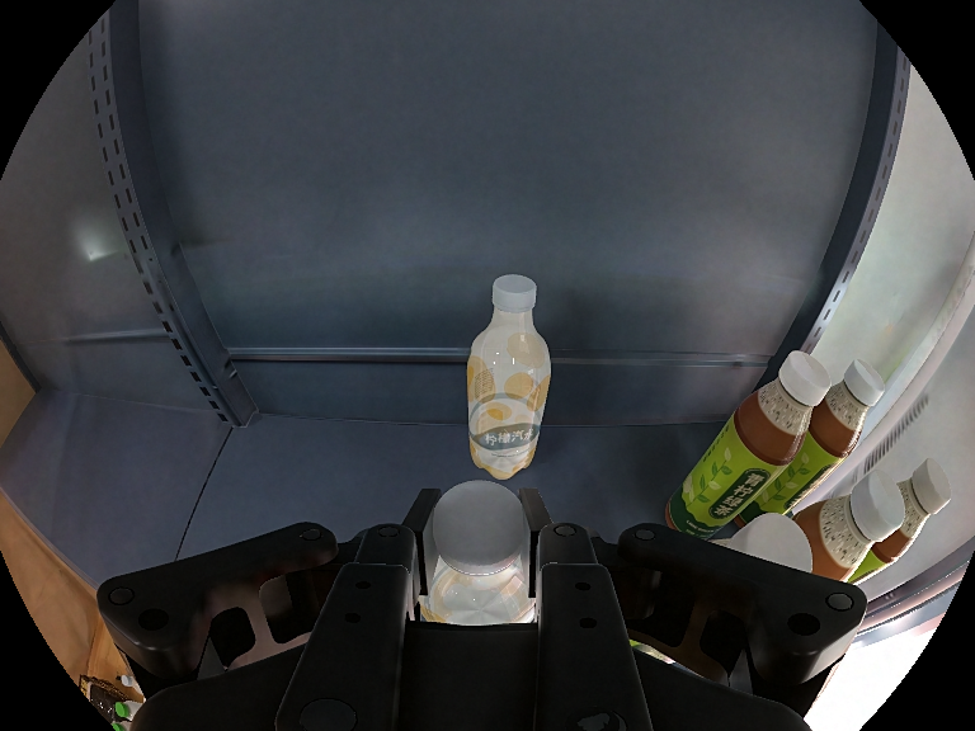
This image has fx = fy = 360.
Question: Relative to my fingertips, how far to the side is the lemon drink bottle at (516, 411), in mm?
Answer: Close to 25 millimetres right.

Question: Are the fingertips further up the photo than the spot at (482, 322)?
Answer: No.

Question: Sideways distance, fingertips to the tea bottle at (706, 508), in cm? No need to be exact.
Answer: It's 19 centimetres right.

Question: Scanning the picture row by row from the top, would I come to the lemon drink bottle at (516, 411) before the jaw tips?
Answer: Yes.

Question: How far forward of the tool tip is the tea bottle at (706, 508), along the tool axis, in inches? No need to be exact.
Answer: 5 inches in the pointing direction.

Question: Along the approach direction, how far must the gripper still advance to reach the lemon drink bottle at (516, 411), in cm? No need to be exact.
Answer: 15 centimetres or so.

